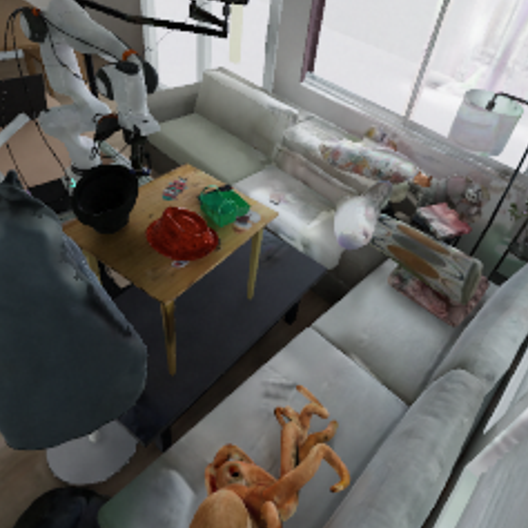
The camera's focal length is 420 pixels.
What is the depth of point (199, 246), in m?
1.387
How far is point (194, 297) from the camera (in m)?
1.928
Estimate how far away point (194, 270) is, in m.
1.358
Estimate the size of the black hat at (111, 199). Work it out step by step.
Real size ≈ 20.0 cm
Opposite edges: (71, 199), (135, 199)
Size in the image = 135 − 71 = 64 px
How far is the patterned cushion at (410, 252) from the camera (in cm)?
201.3
